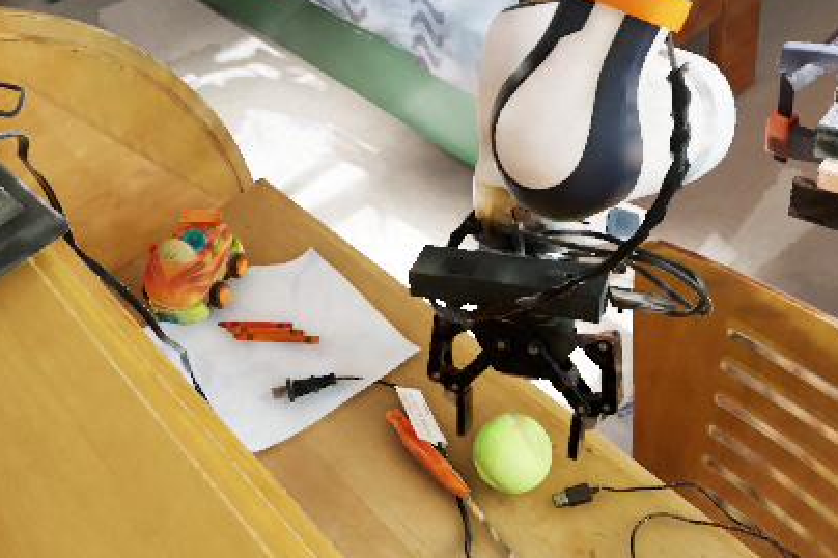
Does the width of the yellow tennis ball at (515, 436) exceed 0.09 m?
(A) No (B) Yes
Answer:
A
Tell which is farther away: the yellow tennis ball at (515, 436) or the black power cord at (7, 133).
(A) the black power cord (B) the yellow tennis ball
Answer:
B
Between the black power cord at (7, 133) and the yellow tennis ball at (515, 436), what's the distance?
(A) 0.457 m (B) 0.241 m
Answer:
A
